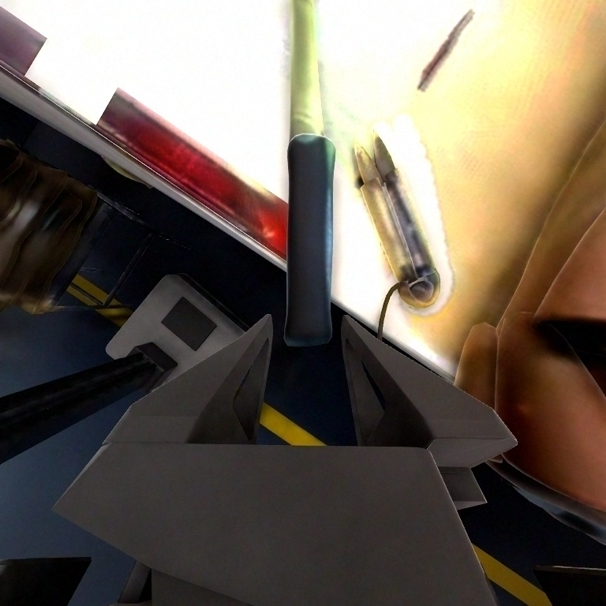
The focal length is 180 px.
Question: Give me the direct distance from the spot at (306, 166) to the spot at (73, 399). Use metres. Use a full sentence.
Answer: The vector from the spot at (306, 166) to the spot at (73, 399) has a length of 0.762 m.

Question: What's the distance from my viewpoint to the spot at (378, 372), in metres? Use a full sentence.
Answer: From the viewpoint of this photo, the spot at (378, 372) is 0.063 m away.

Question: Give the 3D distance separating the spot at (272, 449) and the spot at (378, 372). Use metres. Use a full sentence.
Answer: Taking depth into account, the spot at (272, 449) and the spot at (378, 372) are 0.043 m apart.

